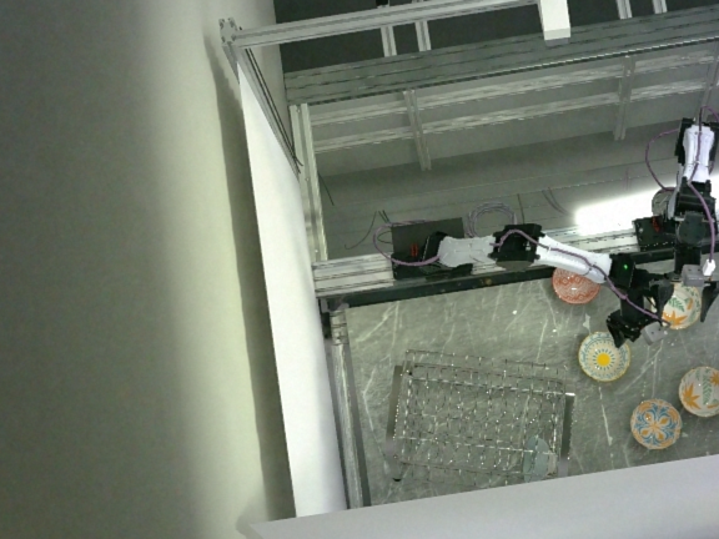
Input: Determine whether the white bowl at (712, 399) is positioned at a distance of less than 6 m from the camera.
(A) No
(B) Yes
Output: (B) Yes
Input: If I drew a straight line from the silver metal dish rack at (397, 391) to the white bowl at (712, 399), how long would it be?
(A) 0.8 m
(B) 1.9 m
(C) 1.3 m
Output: (A) 0.8 m
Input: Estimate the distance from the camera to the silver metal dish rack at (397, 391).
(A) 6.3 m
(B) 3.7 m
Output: (B) 3.7 m
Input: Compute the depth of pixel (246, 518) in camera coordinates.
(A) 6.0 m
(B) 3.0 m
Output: (B) 3.0 m
